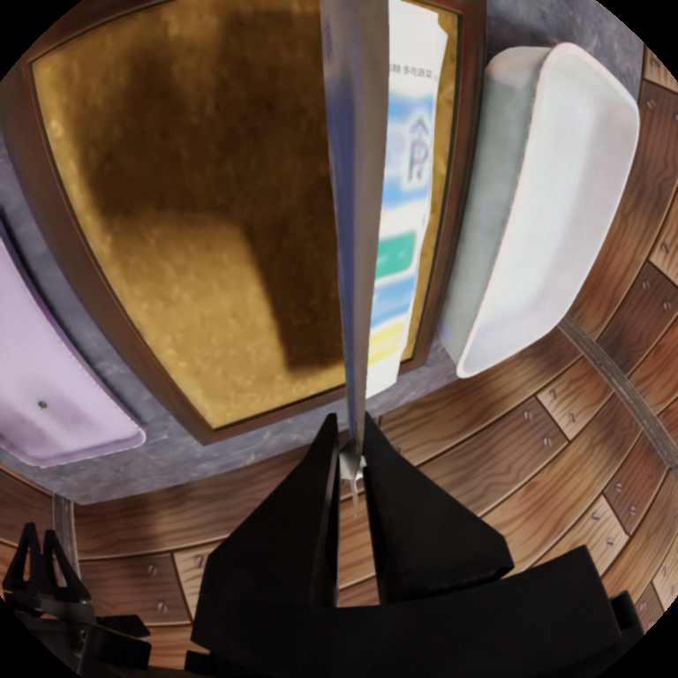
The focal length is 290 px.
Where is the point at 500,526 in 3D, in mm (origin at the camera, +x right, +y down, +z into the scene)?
(247, 288, 338)

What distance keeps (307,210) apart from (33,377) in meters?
0.279

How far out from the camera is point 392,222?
0.151 metres

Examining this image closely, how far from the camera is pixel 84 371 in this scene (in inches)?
6.72

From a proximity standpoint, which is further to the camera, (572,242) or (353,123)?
(572,242)

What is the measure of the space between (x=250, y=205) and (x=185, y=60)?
96 millimetres

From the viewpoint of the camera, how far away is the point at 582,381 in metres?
0.496

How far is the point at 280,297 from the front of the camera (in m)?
0.214

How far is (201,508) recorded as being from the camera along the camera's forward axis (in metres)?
0.376

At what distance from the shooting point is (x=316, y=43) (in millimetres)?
98

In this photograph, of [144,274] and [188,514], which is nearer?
[144,274]

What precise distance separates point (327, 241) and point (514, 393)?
1.615 ft

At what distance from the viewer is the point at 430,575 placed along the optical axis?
0.110ft

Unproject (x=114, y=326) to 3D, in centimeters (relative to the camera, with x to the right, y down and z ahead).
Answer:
(-15.5, -0.9, 16.1)

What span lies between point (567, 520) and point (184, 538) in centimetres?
62.2

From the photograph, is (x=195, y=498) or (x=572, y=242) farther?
(x=195, y=498)

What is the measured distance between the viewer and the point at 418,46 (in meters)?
0.082

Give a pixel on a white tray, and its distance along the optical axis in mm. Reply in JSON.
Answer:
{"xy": [526, 138], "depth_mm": 123}
